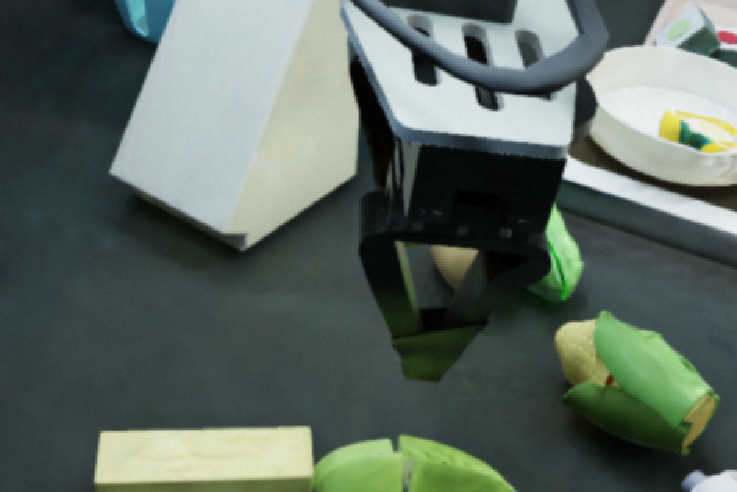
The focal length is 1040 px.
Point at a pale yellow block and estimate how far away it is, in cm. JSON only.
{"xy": [139, 466], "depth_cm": 37.1}
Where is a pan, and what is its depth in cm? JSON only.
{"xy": [626, 135], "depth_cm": 54.5}
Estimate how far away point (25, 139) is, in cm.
57.3
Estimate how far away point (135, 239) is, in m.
0.52
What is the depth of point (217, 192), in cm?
49.8
